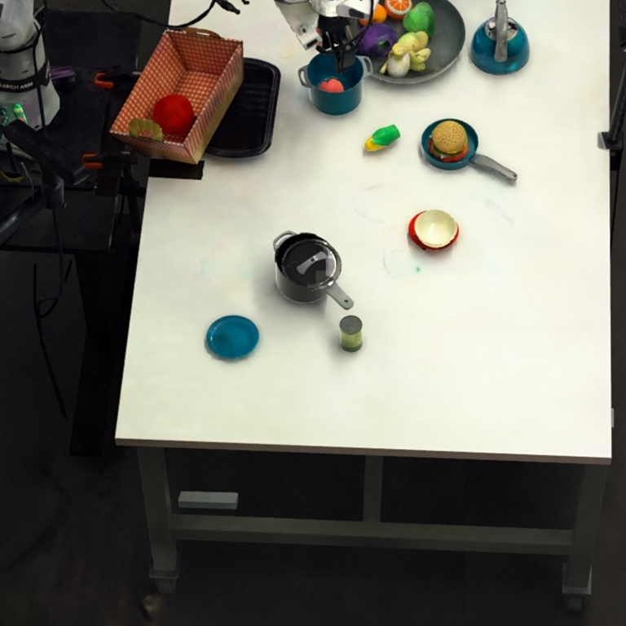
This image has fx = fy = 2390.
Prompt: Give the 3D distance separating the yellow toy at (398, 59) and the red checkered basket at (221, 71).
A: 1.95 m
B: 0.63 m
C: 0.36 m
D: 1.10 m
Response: C

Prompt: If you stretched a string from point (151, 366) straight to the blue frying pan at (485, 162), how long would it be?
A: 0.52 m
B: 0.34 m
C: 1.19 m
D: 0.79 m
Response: D

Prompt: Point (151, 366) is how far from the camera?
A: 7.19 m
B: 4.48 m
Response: B

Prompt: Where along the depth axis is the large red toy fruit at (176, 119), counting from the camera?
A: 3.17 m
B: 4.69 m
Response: B

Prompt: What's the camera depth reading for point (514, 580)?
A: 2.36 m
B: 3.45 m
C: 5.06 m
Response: C

